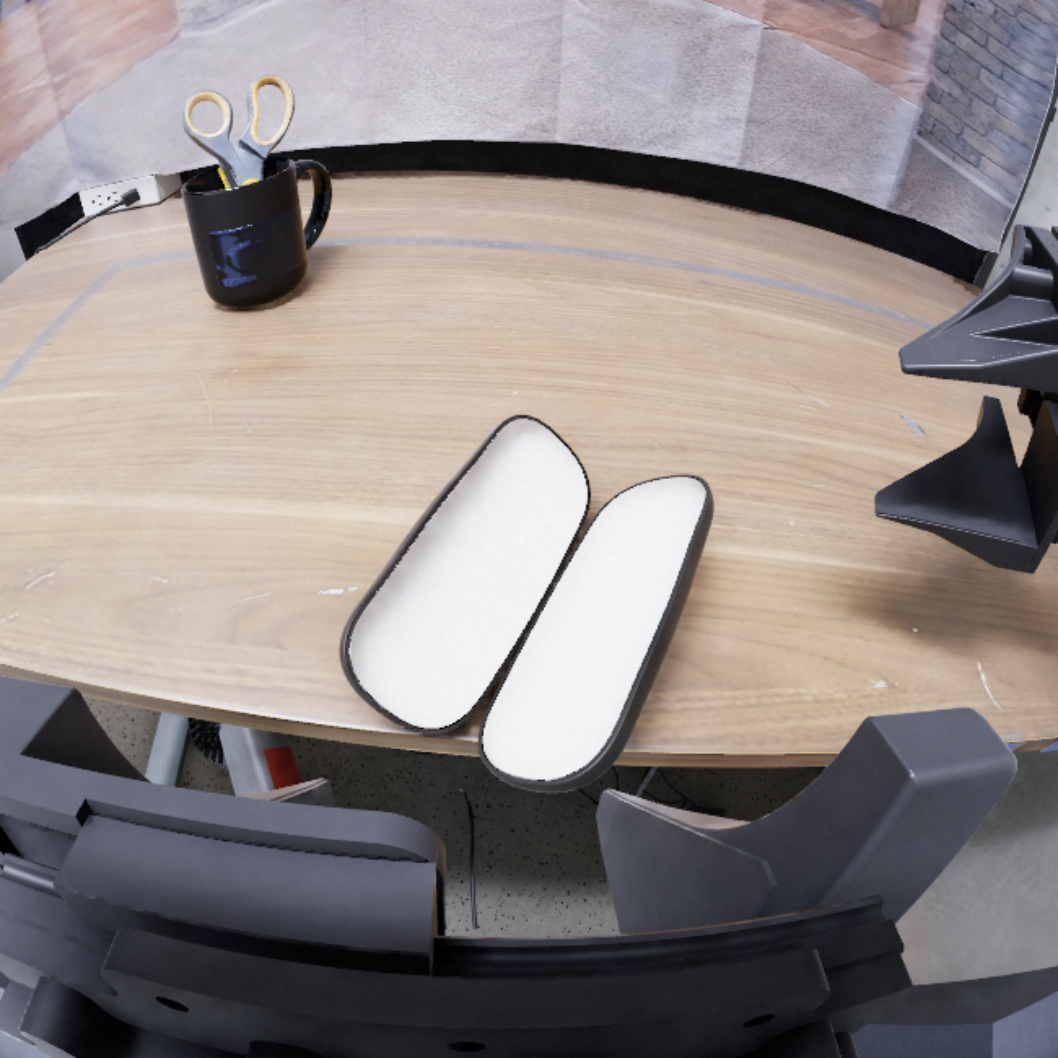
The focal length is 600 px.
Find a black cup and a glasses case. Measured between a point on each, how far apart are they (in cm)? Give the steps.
Black cup: at (267, 259), depth ≈ 39.4 cm
Glasses case: at (534, 487), depth ≈ 29.2 cm
Gap in the image plane ≈ 27.4 cm
Depth gap = 39.4 - 29.2 = 10.2 cm
Total distance = √(gap in the image plane² + depth gap²) = √(27.4² + 10.2²) = 29.2 cm
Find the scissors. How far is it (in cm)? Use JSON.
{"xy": [249, 158], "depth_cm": 37.2}
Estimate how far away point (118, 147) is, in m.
0.552
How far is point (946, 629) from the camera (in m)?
0.268
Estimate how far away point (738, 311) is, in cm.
45.4
